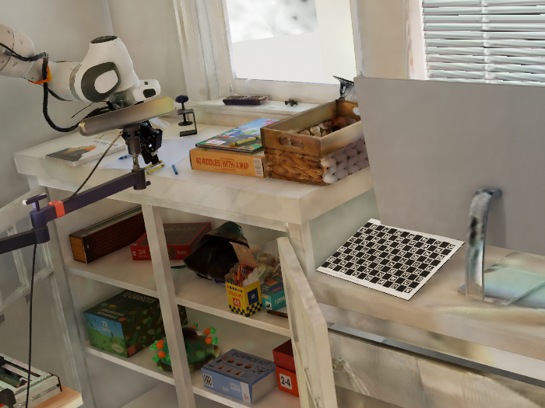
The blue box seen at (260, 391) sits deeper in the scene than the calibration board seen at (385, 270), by 0.49 metres.
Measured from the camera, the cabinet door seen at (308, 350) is 1.98 metres away.
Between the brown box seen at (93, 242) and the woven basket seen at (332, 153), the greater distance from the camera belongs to the brown box.
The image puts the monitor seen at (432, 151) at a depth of 2.08 metres.
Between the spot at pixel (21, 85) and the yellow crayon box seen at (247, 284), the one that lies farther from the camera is the spot at pixel (21, 85).
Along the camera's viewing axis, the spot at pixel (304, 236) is 2.22 metres out.
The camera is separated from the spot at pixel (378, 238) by 2.28 metres.
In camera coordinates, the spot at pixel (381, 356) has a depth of 2.13 metres.
